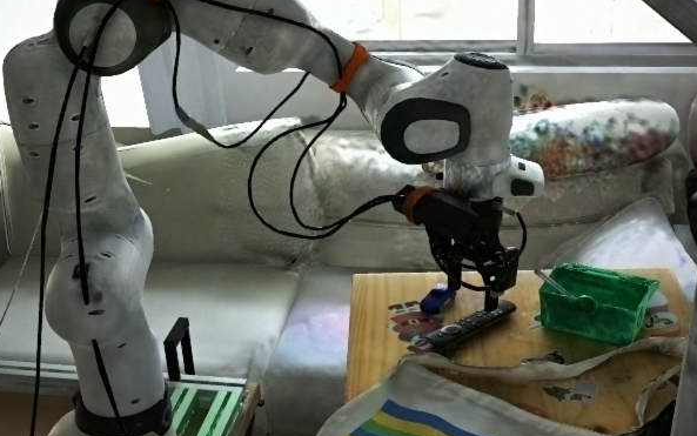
How far does the blue toy car at (x=431, y=303) lie from the point of view of this shot? (in feet)
4.7 ft.
How far back from the lens is the patterned pillow at (x=569, y=126)? (in feet)
8.7 ft.
I need to know: is the black remote control at (x=483, y=321) nearer the camera than pixel (x=28, y=81) is?
No.
Of the green container at (x=591, y=313) and pixel (x=120, y=34), which one is farther from the camera?
The green container at (x=591, y=313).
Say which is more distant from the camera: pixel (x=146, y=350) or pixel (x=643, y=207).
Pixel (x=643, y=207).
what depth is pixel (x=643, y=225) at
(in feet)
8.2 ft.
